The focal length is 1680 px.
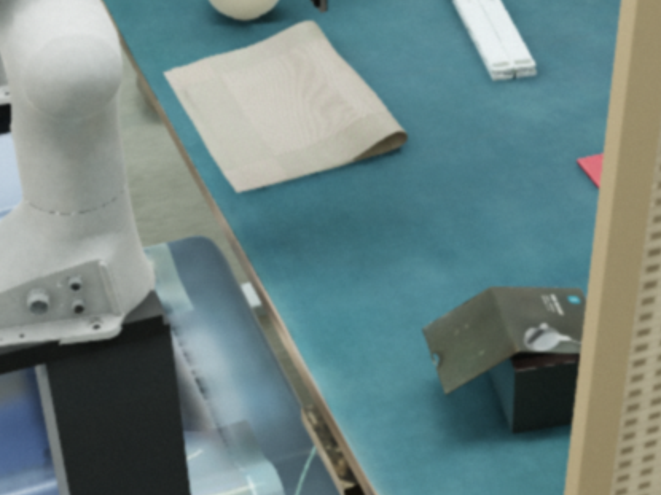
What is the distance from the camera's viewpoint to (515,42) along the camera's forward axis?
7.443 ft

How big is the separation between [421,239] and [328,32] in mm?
492

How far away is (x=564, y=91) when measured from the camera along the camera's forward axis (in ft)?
7.22

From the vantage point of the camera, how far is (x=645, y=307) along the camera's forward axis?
1.37 m

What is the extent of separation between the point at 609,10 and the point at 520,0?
0.13m

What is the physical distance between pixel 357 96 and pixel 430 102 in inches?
4.05

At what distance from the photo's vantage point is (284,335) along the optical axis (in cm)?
184.0

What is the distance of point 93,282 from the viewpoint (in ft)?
5.87

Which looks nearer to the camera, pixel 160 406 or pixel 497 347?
pixel 497 347

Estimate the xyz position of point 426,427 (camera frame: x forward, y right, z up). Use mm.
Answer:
(1705, 97, -183)

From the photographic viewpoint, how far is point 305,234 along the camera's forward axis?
1970 millimetres

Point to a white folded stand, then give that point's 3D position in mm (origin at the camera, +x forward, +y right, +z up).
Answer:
(494, 34), at (2286, 224, 291)

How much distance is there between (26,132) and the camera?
5.530 ft

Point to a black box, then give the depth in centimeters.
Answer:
(512, 349), 163.7 centimeters

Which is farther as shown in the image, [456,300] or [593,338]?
[456,300]

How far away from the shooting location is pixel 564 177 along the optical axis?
204.5 cm

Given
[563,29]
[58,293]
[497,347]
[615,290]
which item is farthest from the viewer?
[563,29]

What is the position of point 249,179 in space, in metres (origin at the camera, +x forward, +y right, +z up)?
(2.057, -0.099, 0.084)

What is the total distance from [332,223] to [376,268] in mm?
101
